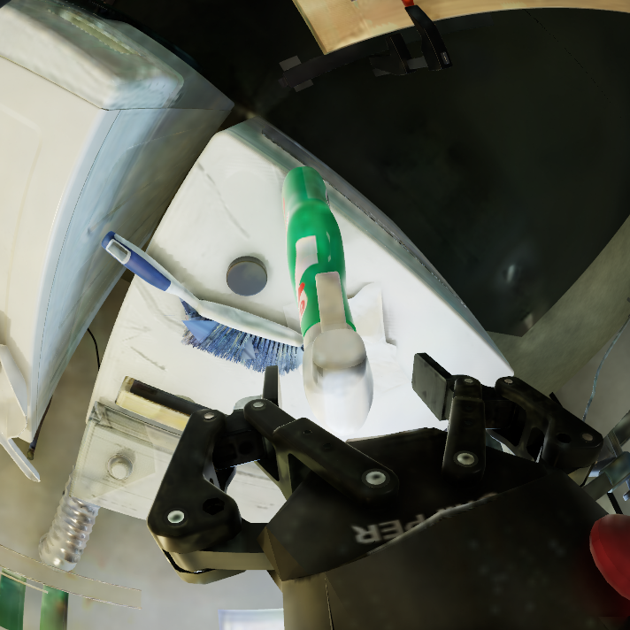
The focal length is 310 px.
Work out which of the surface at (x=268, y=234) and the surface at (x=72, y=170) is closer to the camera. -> the surface at (x=72, y=170)
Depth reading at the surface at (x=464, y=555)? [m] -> 0.028 m
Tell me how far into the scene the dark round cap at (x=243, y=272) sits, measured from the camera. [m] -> 0.368 m
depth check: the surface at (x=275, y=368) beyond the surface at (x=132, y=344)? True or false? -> false
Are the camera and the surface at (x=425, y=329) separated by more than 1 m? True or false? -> false
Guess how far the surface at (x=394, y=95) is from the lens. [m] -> 1.022 m
